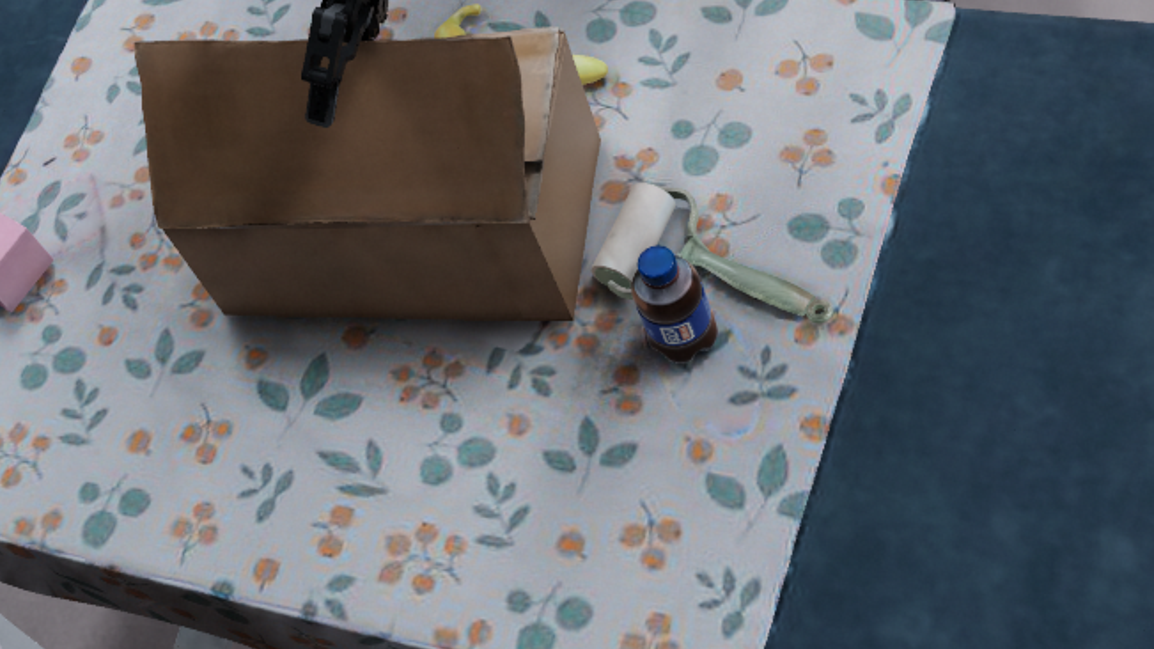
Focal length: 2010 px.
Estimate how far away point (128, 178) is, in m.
2.026
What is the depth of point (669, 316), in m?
1.646
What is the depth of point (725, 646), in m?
1.580
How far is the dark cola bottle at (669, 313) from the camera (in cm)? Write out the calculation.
Real size ~ 5.6 cm
Edges: (643, 323), (707, 299)
Apparent size = sqrt((707 - 643)**2 + (323 - 299)**2) = 68 px
Depth = focal length * real size / apparent size = 2010 * 5.6 / 68 = 165.5 cm
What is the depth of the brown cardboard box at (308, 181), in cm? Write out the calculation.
Real size ~ 39.8 cm
Edges: (150, 187), (595, 172)
Apparent size = sqrt((595 - 150)**2 + (187 - 172)**2) = 445 px
Depth = focal length * real size / apparent size = 2010 * 39.8 / 445 = 179.8 cm
